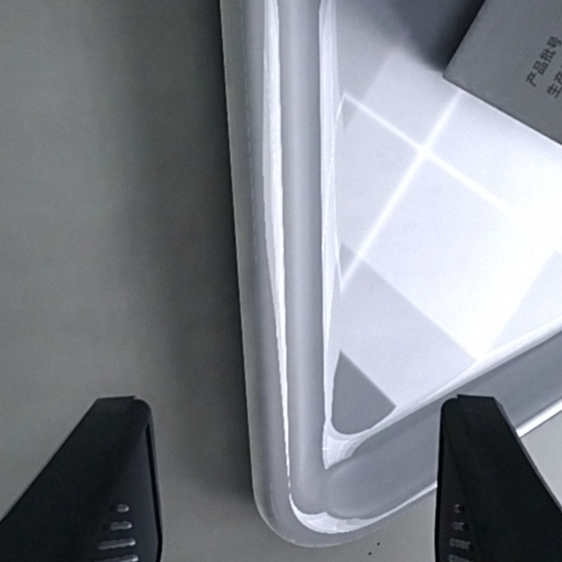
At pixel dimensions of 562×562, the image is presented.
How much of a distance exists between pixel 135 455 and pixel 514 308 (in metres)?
0.128

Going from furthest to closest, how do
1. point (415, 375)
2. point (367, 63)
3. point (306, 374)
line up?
point (415, 375) → point (306, 374) → point (367, 63)

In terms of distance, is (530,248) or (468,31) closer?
(468,31)

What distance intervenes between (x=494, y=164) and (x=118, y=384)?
0.079m

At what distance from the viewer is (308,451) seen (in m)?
0.202

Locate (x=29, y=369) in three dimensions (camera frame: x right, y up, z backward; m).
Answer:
(-0.037, -0.013, -0.157)

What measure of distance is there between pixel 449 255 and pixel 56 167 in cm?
8.6

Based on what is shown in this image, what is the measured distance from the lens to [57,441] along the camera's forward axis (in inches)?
6.64

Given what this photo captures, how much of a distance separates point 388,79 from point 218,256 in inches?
1.54

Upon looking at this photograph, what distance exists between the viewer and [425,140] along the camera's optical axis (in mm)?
176

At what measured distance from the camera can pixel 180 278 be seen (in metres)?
0.165

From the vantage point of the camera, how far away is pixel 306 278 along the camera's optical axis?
174mm

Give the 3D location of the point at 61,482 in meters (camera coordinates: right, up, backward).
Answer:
(-0.021, -0.020, -0.104)

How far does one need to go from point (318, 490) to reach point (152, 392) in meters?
0.047

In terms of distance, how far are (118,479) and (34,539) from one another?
0.012 meters

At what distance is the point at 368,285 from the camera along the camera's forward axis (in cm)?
18.9

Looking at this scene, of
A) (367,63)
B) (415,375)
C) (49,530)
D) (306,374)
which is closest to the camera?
(49,530)

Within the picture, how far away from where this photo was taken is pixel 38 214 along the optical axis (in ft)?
0.470

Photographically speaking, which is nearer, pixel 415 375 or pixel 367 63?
pixel 367 63

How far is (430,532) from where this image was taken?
10.48 inches

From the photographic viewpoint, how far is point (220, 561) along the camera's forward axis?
21.5 centimetres

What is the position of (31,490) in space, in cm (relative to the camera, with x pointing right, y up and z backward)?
(-2.4, -2.0, -10.3)

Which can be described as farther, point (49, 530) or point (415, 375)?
point (415, 375)
